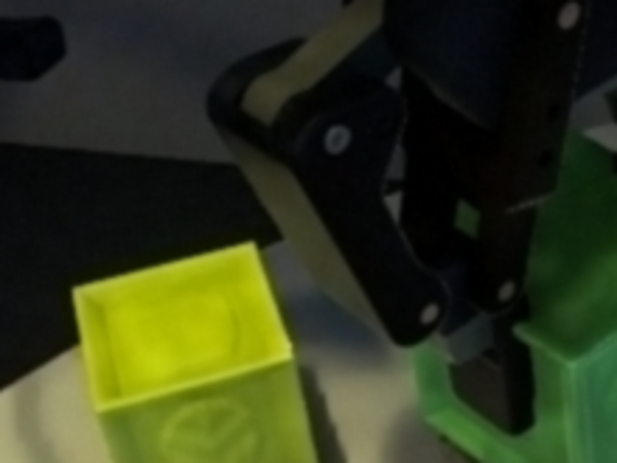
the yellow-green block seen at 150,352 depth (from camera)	46.6 cm
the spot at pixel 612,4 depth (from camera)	30.8 cm
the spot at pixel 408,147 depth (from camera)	32.5 cm
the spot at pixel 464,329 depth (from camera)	32.7 cm
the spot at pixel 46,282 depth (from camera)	179.1 cm
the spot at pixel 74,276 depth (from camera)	179.0 cm
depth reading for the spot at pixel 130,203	187.4 cm
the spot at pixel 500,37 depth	29.3 cm
